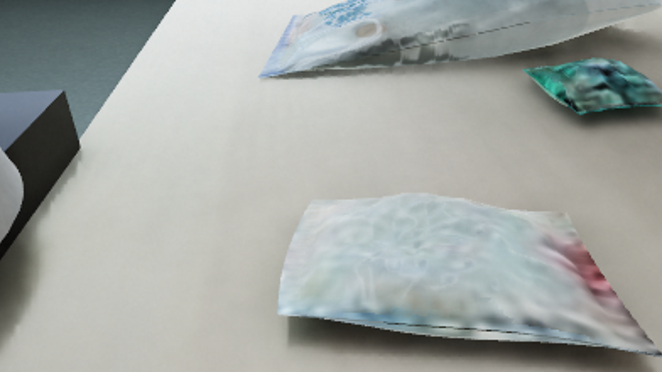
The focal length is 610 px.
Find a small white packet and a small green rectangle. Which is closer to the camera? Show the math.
Small white packet: at (397, 256), depth: about 11.8 cm
Small green rectangle: at (595, 95), depth: about 20.8 cm
Compare the depths: 11.8 < 20.8
Closer: small white packet
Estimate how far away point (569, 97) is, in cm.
20.9
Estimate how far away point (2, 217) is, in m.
0.125
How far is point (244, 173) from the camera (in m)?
0.180
